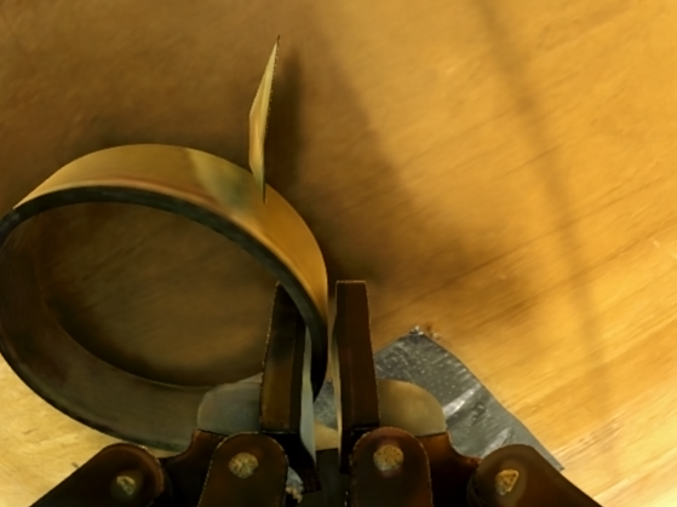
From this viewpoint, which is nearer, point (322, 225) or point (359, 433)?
point (359, 433)

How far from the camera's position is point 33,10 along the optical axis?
0.267ft

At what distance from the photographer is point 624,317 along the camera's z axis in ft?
0.453

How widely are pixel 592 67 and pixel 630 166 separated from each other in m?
0.032

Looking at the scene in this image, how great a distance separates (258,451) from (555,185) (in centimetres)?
9.4

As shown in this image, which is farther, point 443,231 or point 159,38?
point 443,231

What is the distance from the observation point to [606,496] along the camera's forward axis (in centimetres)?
20.8

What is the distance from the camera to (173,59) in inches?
3.57

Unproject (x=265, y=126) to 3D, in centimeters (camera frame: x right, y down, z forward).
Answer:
(-1.2, -2.1, 7.6)

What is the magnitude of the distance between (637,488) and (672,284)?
0.159 metres

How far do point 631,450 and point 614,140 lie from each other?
16.6 cm

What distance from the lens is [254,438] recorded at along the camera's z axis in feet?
0.232

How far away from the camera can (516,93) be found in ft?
0.325

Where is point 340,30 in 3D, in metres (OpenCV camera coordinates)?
(0.001, -0.047, 0.090)

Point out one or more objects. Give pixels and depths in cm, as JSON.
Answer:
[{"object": "tape roll", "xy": [299, 257], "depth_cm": 9.1}]

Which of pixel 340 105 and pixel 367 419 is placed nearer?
pixel 367 419

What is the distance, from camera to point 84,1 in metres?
0.082

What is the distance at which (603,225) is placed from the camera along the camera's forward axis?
0.390 feet
